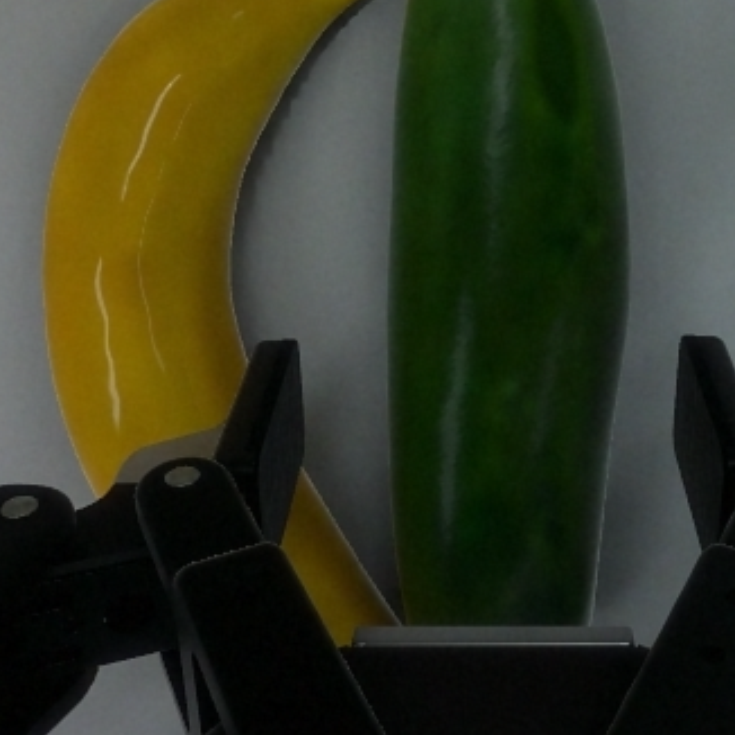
Measure the straight-line distance from the yellow banana @ (179, 368) to the point at (603, 7). Tell me briefly.
Close to 11.1 cm.
how far away is the yellow banana @ (179, 368) from the camera in this shot
Tell me briefly.
I'd estimate 22.7 cm.
Pick the nearer of the green cucumber @ (488, 226) and the point at (621, 535). Tell me briefly.
The closer one is the green cucumber @ (488, 226).
How far is the point at (544, 52) from me, looking through this camera? Tell me briefly.
Somewhere near 19.7 cm.
Please verify whether the lens is less than 43 cm from the point at (443, 228). Write 1 for yes and 0 for no.
1
Roughly how far is the green cucumber @ (488, 226) from the point at (503, 452) in the actual scene? Tell me briefly.
About 4.4 cm, straight-line.
From the camera, how far is the point at (422, 476)? Tell me briefly.
Roughly 22.6 cm.
Quick one: depth of the point at (603, 7)? Tell me briefly.
Looks like 22.5 cm.
